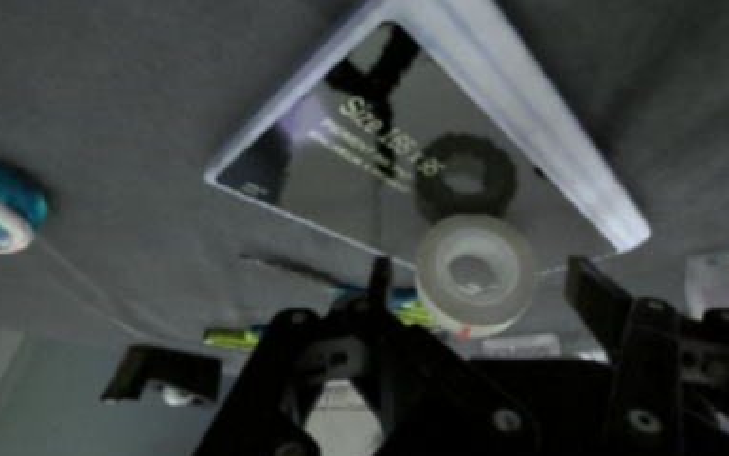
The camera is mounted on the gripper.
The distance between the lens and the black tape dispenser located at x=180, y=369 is 55 cm.
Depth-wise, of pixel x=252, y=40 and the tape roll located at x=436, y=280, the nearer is pixel x=252, y=40.
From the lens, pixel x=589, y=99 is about 12 cm away.
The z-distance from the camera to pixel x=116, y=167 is 18 cm.
